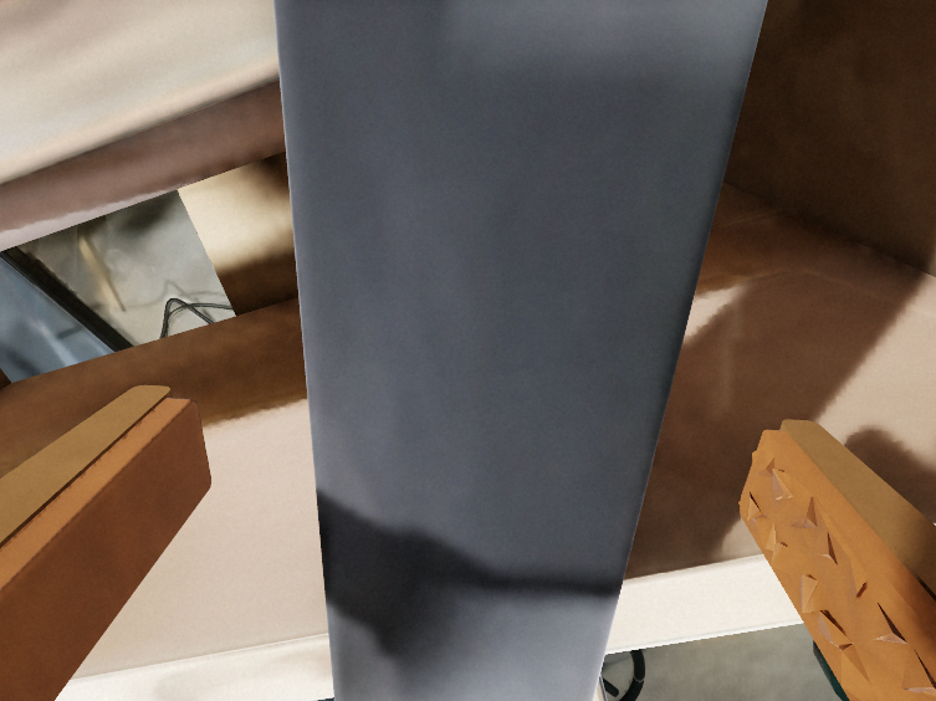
Relative to the gripper, point 799,11 is on the right.
To bring the tool in line with point 198,22, nudge it left.
Looking down the gripper's axis, the fingertips are behind point 799,11 by six inches.
Viewed through the wrist-mounted camera, point 198,22 is displaced vertically from the gripper's boresight by two inches up.
